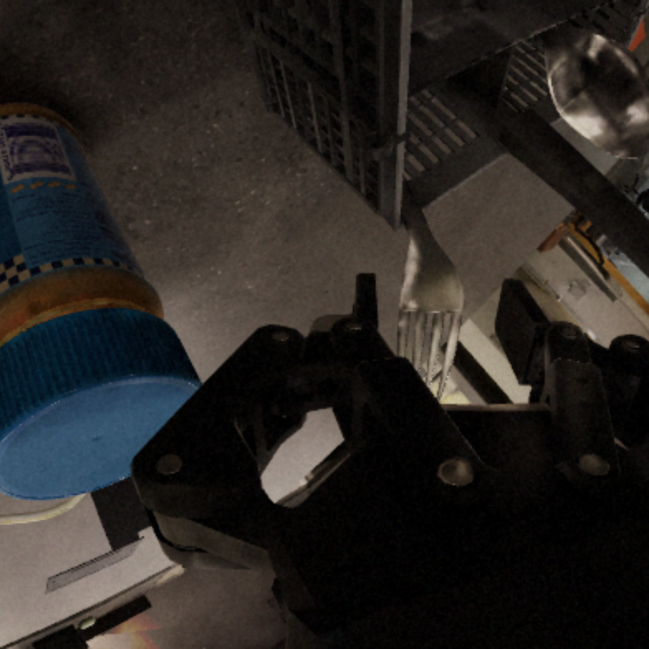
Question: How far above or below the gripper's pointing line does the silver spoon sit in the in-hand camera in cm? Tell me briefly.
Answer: Jog 8.0 centimeters up.

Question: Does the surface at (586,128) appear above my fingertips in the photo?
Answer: Yes.

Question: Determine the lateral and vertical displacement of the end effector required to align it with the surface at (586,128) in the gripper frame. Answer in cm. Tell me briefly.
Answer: Go 5.3 centimeters to the right and 6.3 centimeters up.

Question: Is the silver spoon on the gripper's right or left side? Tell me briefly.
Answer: Hmm, right.

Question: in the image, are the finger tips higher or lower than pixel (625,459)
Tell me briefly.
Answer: The finger tips are higher in the image.

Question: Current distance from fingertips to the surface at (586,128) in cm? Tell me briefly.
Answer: 8.2 centimeters, roughly.

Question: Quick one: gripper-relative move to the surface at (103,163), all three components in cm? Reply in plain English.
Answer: 15.0 centimeters to the left, 4.8 centimeters up and 5.1 centimeters forward from the fingertips.

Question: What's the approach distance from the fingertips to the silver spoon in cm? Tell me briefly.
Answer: Estimated 0.8 centimeters.

